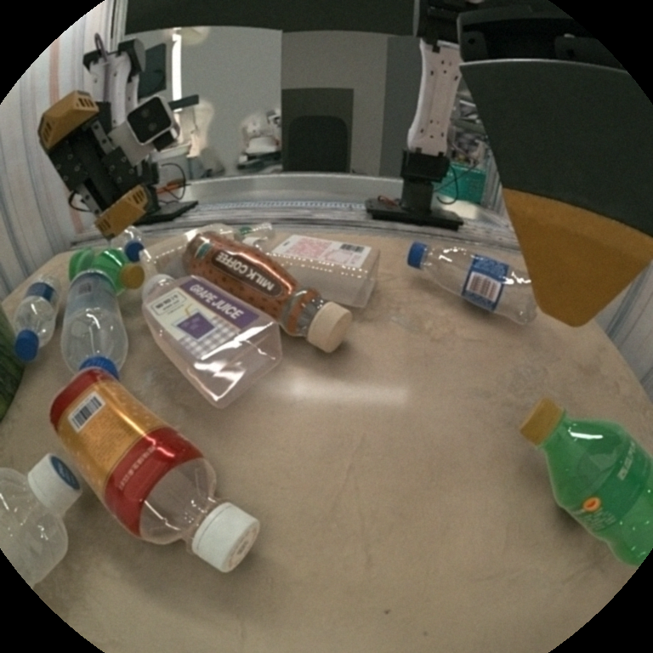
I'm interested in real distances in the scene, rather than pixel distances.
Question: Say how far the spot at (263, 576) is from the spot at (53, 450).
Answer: 184 mm.

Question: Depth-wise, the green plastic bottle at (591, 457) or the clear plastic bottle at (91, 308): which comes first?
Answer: The green plastic bottle.

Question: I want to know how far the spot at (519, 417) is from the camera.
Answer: 161 mm.

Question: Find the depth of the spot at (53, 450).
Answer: 117 mm.

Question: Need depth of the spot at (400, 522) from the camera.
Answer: 115 mm.

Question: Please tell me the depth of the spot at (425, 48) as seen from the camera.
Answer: 197 mm.

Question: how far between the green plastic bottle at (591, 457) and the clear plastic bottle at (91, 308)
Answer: 344 mm.

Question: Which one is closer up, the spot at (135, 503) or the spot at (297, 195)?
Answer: The spot at (135, 503).

